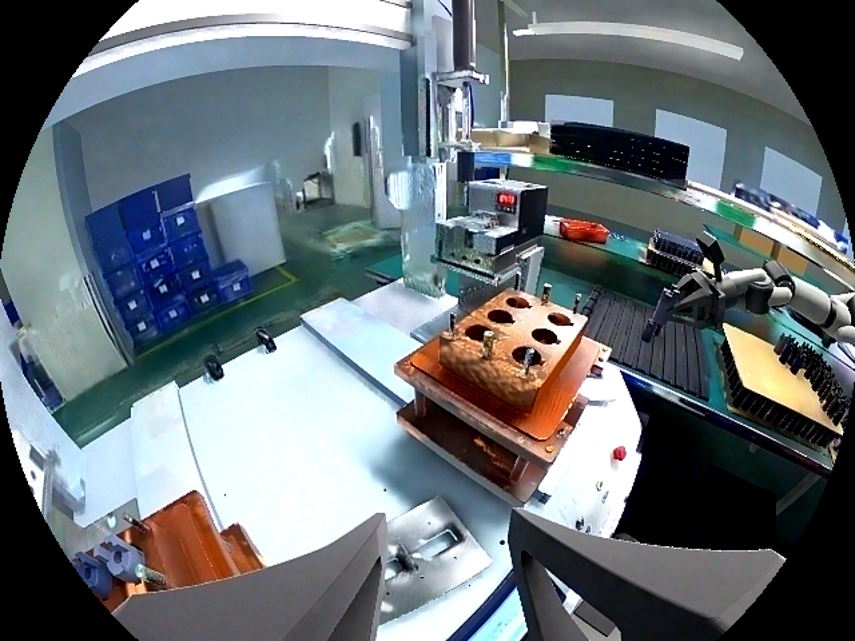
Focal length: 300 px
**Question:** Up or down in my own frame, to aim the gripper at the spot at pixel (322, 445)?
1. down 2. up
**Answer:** 1. down

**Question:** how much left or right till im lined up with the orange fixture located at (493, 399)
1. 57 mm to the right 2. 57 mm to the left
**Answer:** 1. 57 mm to the right

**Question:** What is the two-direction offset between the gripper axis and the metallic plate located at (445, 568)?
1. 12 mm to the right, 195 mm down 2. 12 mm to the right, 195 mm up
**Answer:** 1. 12 mm to the right, 195 mm down

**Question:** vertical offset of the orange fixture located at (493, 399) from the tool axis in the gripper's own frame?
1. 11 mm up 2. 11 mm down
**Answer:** 2. 11 mm down

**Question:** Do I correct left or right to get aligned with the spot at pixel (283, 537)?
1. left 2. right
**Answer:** 1. left

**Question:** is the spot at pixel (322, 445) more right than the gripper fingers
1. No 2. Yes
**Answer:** 1. No

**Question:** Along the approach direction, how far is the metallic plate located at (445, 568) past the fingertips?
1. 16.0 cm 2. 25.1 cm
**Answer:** 1. 16.0 cm

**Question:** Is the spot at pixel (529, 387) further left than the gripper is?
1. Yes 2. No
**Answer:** 2. No

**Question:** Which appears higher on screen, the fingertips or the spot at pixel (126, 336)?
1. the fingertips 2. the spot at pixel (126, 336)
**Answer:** 2. the spot at pixel (126, 336)

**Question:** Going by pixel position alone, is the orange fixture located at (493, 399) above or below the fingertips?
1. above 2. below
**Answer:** 1. above

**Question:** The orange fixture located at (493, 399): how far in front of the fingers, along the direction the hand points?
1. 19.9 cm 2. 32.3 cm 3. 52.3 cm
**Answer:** 1. 19.9 cm

